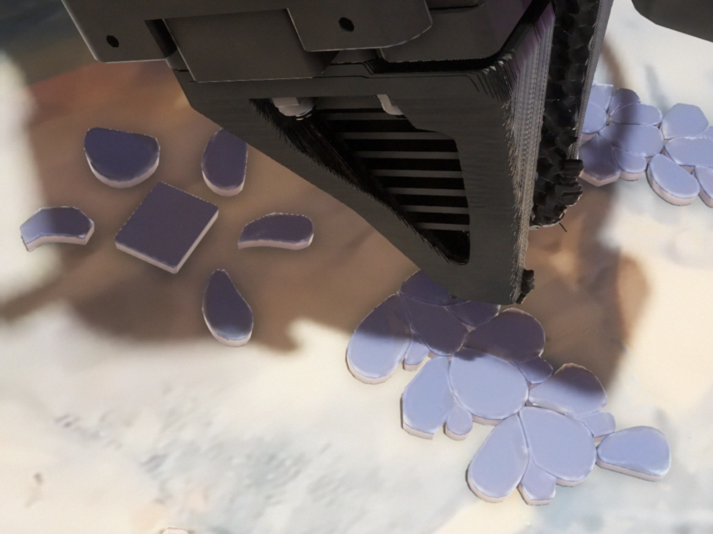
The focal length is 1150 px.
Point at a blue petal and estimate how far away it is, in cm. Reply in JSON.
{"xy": [633, 451], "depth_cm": 26.0}
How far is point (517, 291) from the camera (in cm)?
23.6
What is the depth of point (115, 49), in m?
0.183
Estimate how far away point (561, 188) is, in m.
0.246
